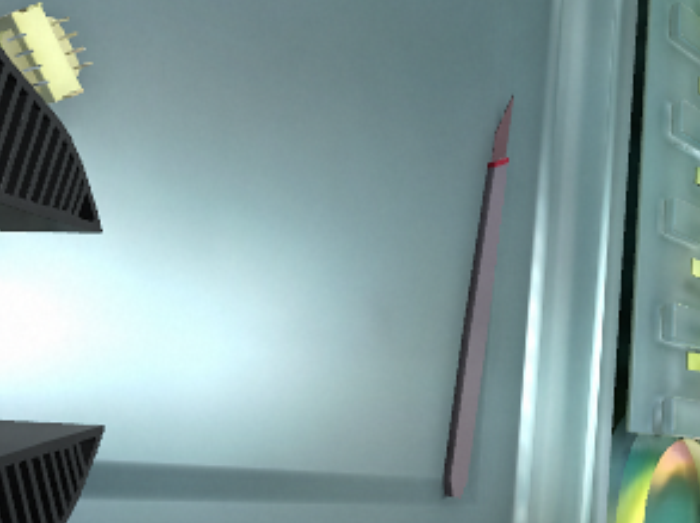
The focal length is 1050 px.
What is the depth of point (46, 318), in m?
0.21
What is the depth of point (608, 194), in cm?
35.5
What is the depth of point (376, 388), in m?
0.29
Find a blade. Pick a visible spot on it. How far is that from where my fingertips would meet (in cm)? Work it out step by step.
Where the fingertips would meet: at (28, 326), depth ≈ 17.6 cm
Blade: at (476, 314), depth ≈ 32.0 cm
Ahead = object depth − fingertip depth = 32.0 − 17.6 = 14.4 cm
Right of the fingertips ≈ 7.1 cm
Down from the fingertips ≈ -0.2 cm
Straight-line distance = √(ahead² + right² + down²) = √(14.4² + 7.1² + (-0.2)²) = 16.1 cm
